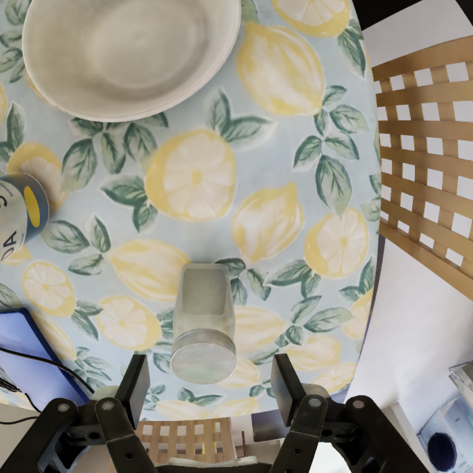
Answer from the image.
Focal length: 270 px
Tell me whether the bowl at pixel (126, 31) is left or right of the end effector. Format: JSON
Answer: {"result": "left"}
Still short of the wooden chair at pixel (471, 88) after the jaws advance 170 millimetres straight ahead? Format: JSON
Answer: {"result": false}
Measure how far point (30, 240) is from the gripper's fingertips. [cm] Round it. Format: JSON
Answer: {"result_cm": 18}
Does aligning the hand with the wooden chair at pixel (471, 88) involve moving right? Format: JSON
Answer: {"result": true}
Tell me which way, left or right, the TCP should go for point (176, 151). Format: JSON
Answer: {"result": "left"}
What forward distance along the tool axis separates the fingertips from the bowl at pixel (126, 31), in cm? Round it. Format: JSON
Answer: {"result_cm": 6}
